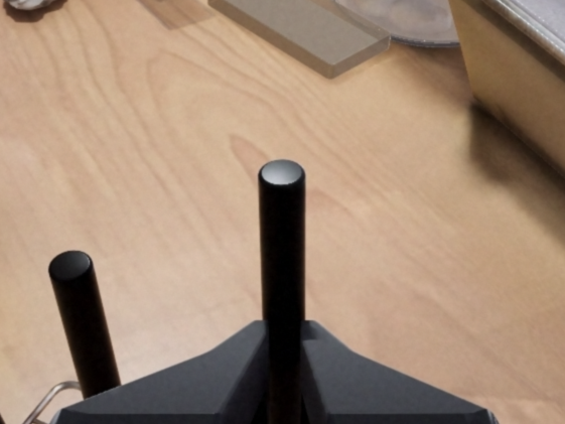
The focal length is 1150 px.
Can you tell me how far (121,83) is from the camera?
1.682 feet

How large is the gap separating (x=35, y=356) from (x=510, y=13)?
0.213 metres

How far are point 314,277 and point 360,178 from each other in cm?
6.2

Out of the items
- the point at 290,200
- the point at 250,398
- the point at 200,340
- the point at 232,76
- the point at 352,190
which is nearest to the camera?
the point at 250,398

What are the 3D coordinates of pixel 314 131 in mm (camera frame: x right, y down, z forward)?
(14, -35, 496)

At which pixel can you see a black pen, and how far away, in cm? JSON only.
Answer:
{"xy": [77, 325], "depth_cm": 20.4}

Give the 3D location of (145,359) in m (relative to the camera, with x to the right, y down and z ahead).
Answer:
(-0.047, 0.050, 0.395)

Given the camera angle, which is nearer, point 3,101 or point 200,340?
point 200,340

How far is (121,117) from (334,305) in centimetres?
13.8

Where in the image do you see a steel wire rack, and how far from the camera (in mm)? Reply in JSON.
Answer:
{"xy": [42, 404], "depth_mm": 307}

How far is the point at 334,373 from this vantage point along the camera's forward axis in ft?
0.499

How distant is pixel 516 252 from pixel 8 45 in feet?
0.816

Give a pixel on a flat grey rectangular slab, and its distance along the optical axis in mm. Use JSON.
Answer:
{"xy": [273, 13], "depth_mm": 547}

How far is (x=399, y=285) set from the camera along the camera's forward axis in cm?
43.0

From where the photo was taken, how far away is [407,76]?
0.533 meters

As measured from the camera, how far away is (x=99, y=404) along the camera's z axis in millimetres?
133

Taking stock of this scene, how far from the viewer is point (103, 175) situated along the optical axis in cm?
46.5

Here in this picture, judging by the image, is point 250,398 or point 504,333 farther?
point 504,333

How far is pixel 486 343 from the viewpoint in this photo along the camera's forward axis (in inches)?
16.17

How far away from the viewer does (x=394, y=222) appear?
17.96 inches
